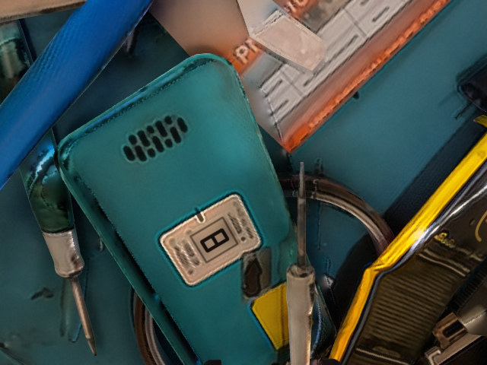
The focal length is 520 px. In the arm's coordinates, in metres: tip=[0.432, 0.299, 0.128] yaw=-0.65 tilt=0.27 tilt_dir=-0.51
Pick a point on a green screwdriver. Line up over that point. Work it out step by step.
Green screwdriver: pixel (45, 179)
Going straight down, the gripper lands at: (221, 258)
Offset right in the image ≈ -0.044 m
Offset up in the image ≈ 0.032 m
Image right, in the arm's axes = (cos(yaw), sin(yaw)) = (cos(-0.65), sin(-0.65)) = (0.796, -0.605)
Image up, in the arm's axes = (-sin(yaw), cos(yaw)) = (0.605, 0.796)
Move = offset right × image right + offset up × image up = -0.044 × (0.796, -0.605) + 0.032 × (0.605, 0.796) = (-0.016, 0.052) m
New position = tip + move = (0.432, 0.299) + (-0.016, 0.052) = (0.416, 0.351) m
Length of the move = √((-0.016)² + 0.052²) = 0.054 m
Lined up to begin with (within 0.02 m)? 0.054 ≥ 0.02, so no
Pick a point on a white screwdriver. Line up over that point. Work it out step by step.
White screwdriver: pixel (297, 271)
Going straight down, the gripper lands at: (221, 258)
Offset right in the image ≈ 0.020 m
Offset up in the image ≈ -0.001 m
Image right, in the arm's axes = (cos(yaw), sin(yaw)) = (cos(-0.65), sin(-0.65)) = (0.796, -0.605)
Image up, in the arm's axes = (-sin(yaw), cos(yaw)) = (0.605, 0.796)
Move = offset right × image right + offset up × image up = 0.020 × (0.796, -0.605) + (-0.001) × (0.605, 0.796) = (0.015, -0.013) m
New position = tip + move = (0.432, 0.299) + (0.015, -0.013) = (0.447, 0.286) m
Length of the move = √(0.015² + (-0.013)²) = 0.01985 m
Lined up to begin with (within 0.02 m)? 0.01985 < 0.02, so yes
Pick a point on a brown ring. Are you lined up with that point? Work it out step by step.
Brown ring: pixel (347, 198)
Going straight down, the gripper lands at: (221, 258)
Offset right in the image ≈ 0.040 m
Offset up in the image ≈ 0.014 m
Image right, in the arm's axes = (cos(yaw), sin(yaw)) = (cos(-0.65), sin(-0.65)) = (0.796, -0.605)
Image up, in the arm's axes = (-sin(yaw), cos(yaw)) = (0.605, 0.796)
Move = offset right × image right + offset up × image up = 0.040 × (0.796, -0.605) + 0.014 × (0.605, 0.796) = (0.040, -0.013) m
New position = tip + move = (0.432, 0.299) + (0.040, -0.013) = (0.472, 0.286) m
Length of the move = √(0.040² + (-0.013)²) = 0.042 m
Lined up (within 0.02 m)? 0.042 ≥ 0.02, so no
